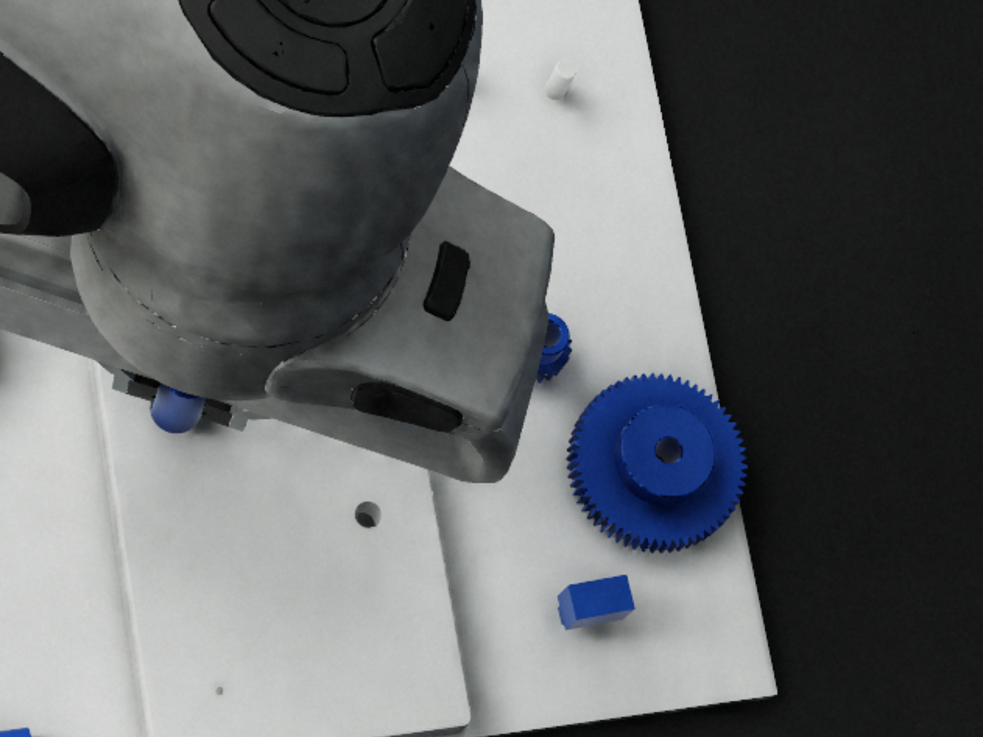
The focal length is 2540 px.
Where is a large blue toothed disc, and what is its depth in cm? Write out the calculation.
Pixel: (675, 432)
Edge pixels: (593, 400), (719, 526)
Apparent size = √((719 − 593)² + (526 − 400)²) = 178 px
True size ≈ 6.2 cm
Distance = focal length × true size ÷ apparent size = 2540 × 6.2 ÷ 178 = 88.5 cm
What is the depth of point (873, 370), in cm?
92.6
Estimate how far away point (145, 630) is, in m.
0.826
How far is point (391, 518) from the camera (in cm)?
85.3
